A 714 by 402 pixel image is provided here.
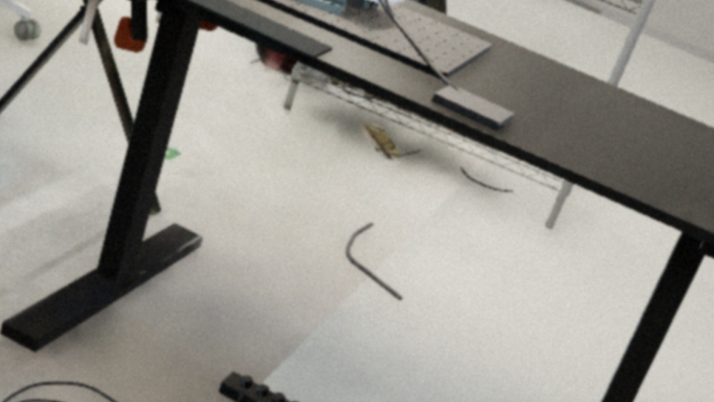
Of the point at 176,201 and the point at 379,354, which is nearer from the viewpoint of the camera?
the point at 379,354

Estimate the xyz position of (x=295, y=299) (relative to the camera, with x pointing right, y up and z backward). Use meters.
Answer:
(-0.136, -0.219, -2.546)

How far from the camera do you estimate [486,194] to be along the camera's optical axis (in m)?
3.477

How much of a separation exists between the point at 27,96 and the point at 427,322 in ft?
4.044

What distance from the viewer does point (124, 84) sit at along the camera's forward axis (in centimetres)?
331.1

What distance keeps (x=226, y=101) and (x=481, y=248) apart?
917 millimetres

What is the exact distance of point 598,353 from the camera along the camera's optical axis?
2.790m

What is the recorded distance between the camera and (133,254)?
233.6 centimetres

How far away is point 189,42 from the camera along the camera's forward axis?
84.60 inches

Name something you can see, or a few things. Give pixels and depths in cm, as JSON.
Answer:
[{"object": "black rectangular slab", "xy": [255, 27], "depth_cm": 174.1}]

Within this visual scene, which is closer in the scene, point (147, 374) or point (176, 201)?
point (147, 374)

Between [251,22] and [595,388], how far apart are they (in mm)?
1333

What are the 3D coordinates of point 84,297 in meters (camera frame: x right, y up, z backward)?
(-0.530, -0.188, -2.228)

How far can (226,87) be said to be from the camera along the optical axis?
11.666ft

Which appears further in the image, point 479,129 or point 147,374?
point 147,374

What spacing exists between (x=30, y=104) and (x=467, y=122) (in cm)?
167.1

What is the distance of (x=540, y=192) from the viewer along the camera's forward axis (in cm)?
364.1

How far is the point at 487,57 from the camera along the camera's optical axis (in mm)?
2034
